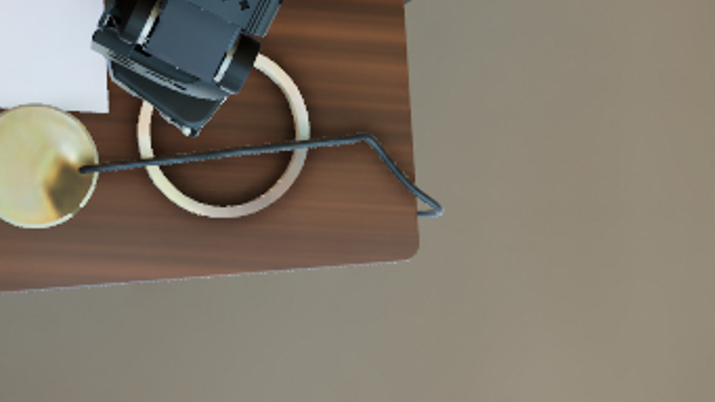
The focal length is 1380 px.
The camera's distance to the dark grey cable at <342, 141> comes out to 741 millimetres.
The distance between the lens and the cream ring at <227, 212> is 729 millimetres.
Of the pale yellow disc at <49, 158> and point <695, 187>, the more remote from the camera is point <695, 187>.
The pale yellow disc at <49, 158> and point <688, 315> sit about 1060 millimetres from each other.
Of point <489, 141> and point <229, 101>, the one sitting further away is point <489, 141>.
